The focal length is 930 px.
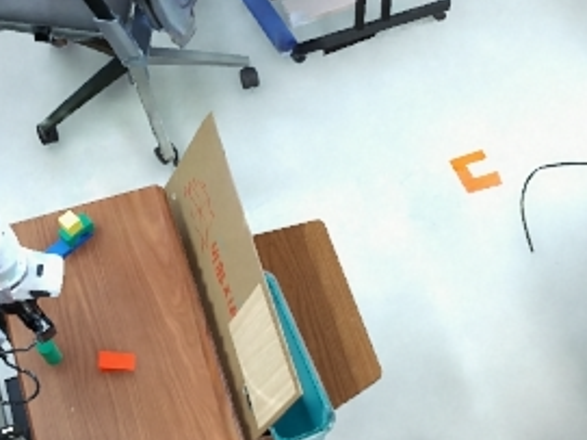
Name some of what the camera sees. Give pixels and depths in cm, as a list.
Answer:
- wooden board [263,352]: 162.6 cm

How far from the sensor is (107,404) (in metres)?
1.652

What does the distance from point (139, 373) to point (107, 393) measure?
0.217 feet

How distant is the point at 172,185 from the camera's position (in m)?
1.954

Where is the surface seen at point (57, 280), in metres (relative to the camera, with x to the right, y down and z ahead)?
(-0.360, 0.096, 1.447)

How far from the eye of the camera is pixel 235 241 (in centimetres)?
172.2

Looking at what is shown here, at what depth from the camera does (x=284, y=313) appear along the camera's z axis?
172.3 cm

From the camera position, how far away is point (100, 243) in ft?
5.958

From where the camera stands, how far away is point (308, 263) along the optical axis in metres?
1.942

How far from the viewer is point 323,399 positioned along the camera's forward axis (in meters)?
1.635

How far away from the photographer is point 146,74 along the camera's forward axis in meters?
2.777

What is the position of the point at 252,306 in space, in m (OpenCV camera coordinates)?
(-0.073, 0.157, 1.661)
